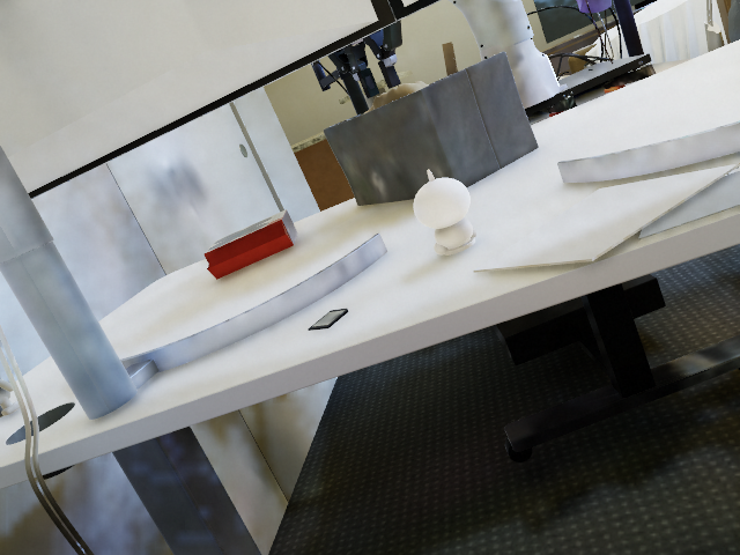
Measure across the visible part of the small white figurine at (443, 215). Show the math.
Actual size ≈ 6.5 cm
Endpoints: (437, 178), (450, 254)
Size in the image = √((450 - 437)² + (254 - 178)²) = 77 px
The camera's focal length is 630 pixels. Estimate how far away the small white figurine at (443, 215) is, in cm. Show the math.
Depth = focal length × actual size / size in the image = 630 × 6.5 / 77 = 53.2 cm
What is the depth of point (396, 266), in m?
0.578
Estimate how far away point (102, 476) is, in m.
1.196
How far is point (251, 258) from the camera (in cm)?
91.8
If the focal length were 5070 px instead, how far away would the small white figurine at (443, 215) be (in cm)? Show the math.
Depth = focal length × actual size / size in the image = 5070 × 6.5 / 77 = 428.0 cm
